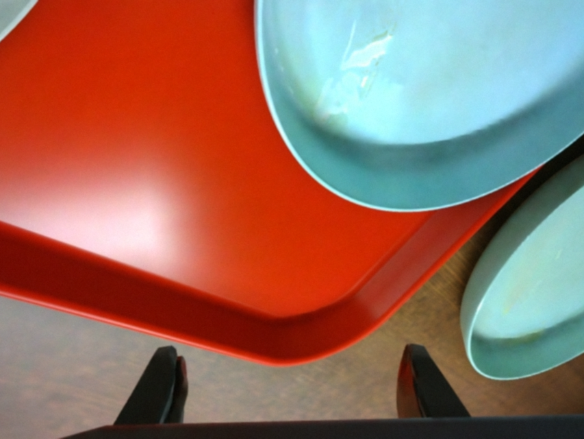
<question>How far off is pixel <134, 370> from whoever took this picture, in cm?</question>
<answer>Approximately 28.2 cm</answer>
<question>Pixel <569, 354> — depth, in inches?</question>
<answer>Approximately 17.2 in</answer>
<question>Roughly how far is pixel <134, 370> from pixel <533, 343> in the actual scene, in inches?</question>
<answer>Approximately 10.9 in</answer>
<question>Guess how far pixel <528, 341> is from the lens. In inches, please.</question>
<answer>Approximately 17.0 in</answer>
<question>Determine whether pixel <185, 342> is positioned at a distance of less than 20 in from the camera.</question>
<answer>Yes</answer>
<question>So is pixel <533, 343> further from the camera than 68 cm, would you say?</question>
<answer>No</answer>
